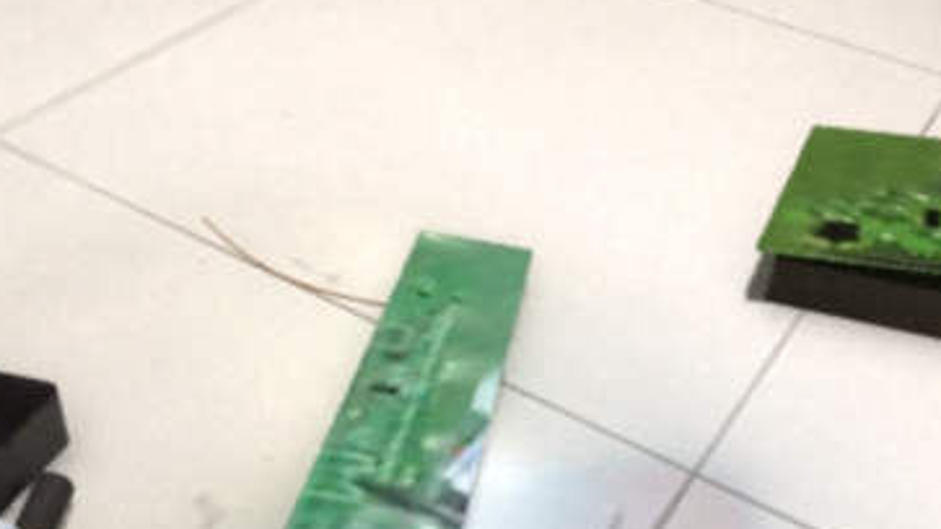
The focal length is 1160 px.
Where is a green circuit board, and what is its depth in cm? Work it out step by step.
Pixel: (441, 353)
Edge pixels: (339, 407), (481, 443)
Size in the image = √((481 - 339)² + (443 - 407)²) = 146 px
Real size ≈ 6.0 cm
Depth = focal length × real size / size in the image = 1160 × 6.0 / 146 = 47.7 cm
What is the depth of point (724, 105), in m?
0.72
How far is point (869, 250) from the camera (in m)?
0.54
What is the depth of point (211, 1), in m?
0.78
